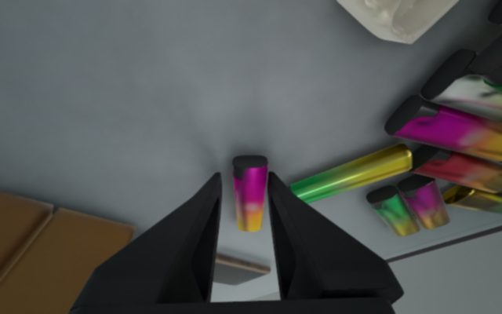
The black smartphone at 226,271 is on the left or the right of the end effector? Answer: Left
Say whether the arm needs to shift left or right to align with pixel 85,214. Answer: Left
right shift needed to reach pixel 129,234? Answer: No
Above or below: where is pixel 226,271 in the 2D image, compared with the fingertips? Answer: Below
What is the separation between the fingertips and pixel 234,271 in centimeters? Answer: 16.7 cm
